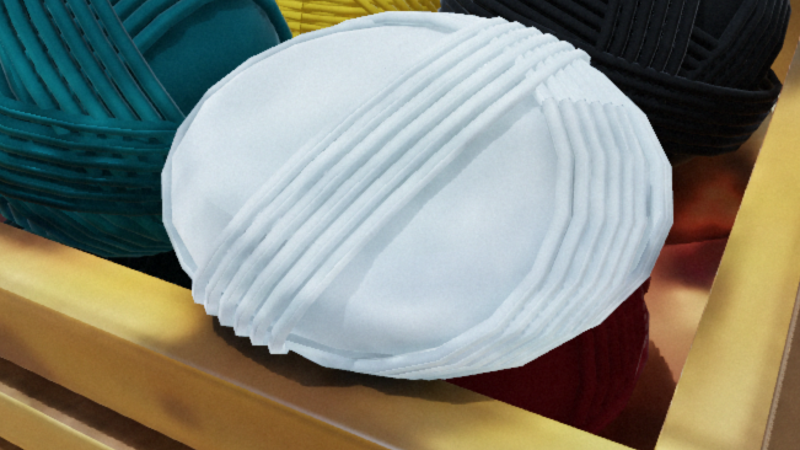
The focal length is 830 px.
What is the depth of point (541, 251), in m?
0.116
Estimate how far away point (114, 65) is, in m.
0.171
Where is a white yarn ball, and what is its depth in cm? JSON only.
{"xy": [431, 193], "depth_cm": 12.0}
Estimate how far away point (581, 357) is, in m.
0.169
